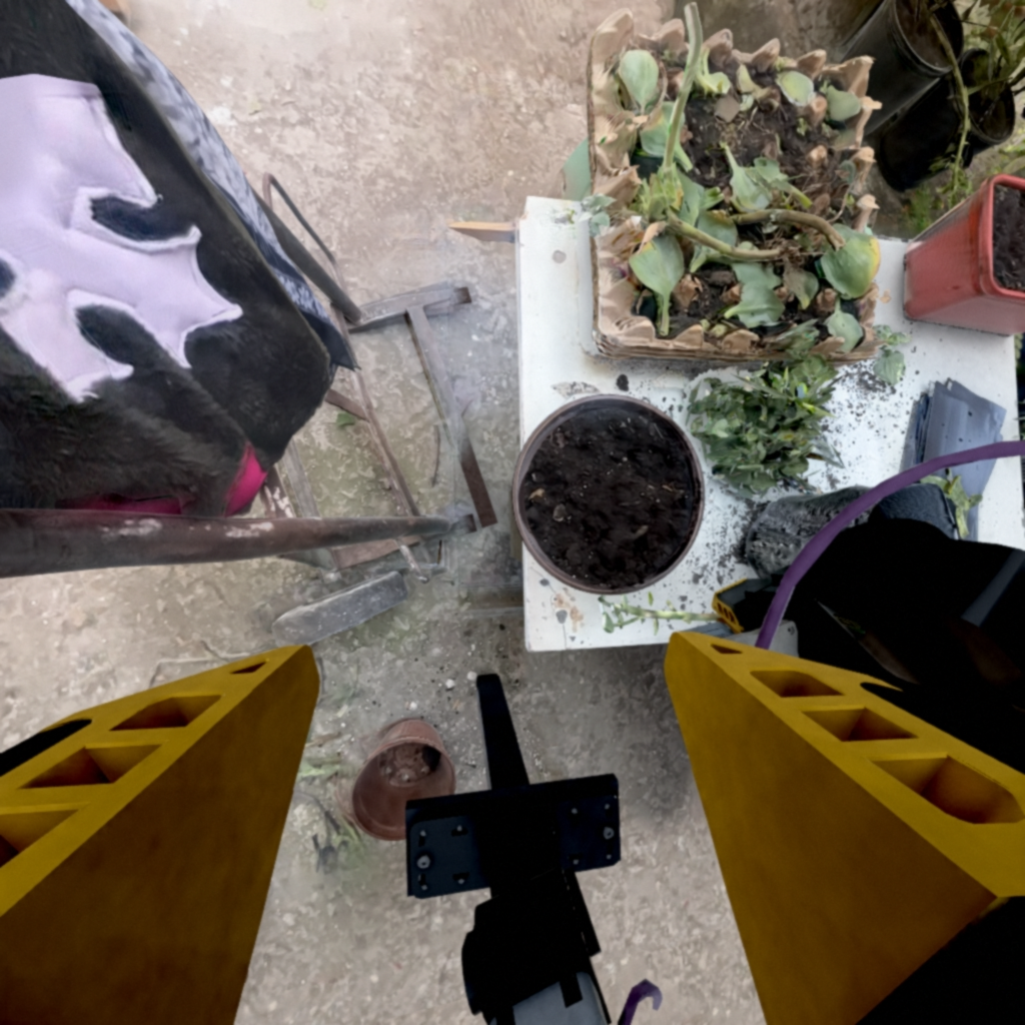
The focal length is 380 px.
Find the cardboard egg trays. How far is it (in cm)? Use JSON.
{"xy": [779, 141], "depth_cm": 39.0}
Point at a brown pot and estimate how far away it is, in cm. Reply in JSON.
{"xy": [415, 746], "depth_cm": 67.5}
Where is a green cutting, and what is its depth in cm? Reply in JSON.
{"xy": [607, 624], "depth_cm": 34.5}
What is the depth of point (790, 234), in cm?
37.3
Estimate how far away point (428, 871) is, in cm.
35.1
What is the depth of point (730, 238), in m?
0.362
